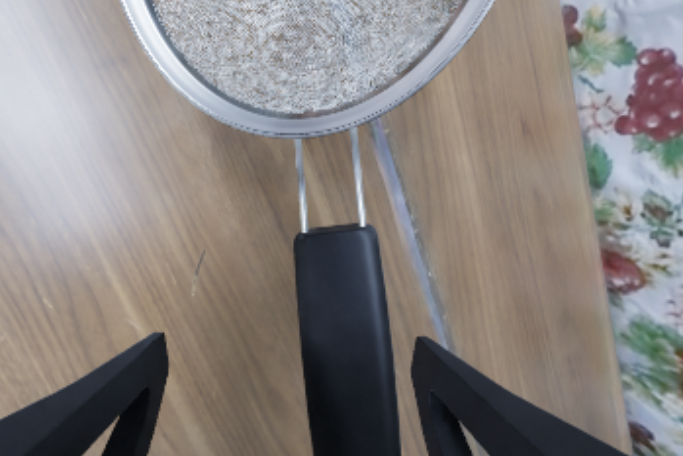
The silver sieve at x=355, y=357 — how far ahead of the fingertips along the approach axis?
1.4 cm

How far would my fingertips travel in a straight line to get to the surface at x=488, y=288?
38.5 cm

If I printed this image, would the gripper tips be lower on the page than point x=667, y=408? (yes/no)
no

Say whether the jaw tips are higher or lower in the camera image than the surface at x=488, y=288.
lower

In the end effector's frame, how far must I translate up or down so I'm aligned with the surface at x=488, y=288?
down by 16.2 cm

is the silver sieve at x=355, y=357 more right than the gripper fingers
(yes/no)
yes

